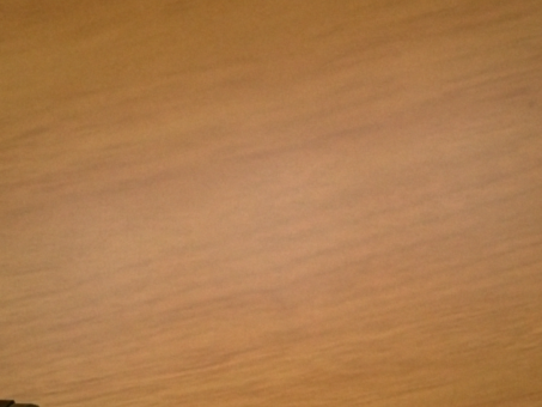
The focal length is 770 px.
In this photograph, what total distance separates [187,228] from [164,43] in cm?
5.4

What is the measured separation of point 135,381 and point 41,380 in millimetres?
30

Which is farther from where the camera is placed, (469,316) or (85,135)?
(469,316)

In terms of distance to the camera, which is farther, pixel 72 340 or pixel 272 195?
pixel 72 340

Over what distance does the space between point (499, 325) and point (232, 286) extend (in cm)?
8.5

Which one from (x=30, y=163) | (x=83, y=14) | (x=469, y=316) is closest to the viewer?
(x=83, y=14)

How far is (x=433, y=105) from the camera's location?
0.201m

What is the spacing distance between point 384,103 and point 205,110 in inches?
1.85

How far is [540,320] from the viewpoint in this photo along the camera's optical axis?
0.237 m

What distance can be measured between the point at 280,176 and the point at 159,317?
0.061m

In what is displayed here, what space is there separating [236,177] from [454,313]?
82mm

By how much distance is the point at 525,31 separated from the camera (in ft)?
0.625

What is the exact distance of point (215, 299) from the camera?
233 mm

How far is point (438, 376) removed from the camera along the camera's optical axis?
248 millimetres

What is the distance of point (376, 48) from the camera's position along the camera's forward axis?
0.193 metres

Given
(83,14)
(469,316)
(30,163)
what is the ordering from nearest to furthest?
(83,14) → (30,163) → (469,316)

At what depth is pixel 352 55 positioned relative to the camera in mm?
194

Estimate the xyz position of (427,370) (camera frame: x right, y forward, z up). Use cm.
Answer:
(5.1, 24.7, -5.5)

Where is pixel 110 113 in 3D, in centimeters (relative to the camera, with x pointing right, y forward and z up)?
(-4.2, 20.2, 2.3)

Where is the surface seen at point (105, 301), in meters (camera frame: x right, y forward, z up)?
(-0.049, 0.233, -0.029)

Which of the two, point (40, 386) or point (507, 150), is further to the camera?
point (40, 386)

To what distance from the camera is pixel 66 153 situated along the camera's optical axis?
0.684 ft

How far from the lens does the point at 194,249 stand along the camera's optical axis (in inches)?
8.80
